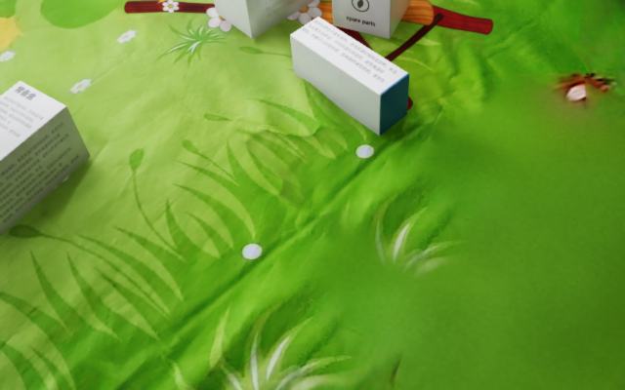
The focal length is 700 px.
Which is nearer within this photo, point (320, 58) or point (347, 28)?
point (320, 58)

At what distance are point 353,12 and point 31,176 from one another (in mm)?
216

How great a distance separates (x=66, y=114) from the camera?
14.60 inches

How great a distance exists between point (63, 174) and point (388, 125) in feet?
0.60

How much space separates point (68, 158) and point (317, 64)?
0.15 metres

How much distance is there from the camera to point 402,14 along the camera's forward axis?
0.46 m

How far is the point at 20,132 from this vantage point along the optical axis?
1.176 ft

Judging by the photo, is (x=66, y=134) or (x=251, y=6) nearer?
(x=66, y=134)

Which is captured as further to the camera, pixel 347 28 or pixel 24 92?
pixel 347 28

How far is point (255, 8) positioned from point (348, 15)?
0.193 ft

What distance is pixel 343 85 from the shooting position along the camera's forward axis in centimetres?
39.2

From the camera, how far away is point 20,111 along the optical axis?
367mm

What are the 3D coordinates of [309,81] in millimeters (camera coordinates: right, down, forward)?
(-2, -68, 420)

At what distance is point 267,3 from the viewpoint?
444mm

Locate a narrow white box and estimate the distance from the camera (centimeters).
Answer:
[374,80], 37.7 centimeters

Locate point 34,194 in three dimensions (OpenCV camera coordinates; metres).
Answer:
(-0.149, 0.000, 0.376)

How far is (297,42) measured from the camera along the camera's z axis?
403 mm

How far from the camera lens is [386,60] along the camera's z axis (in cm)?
38.6
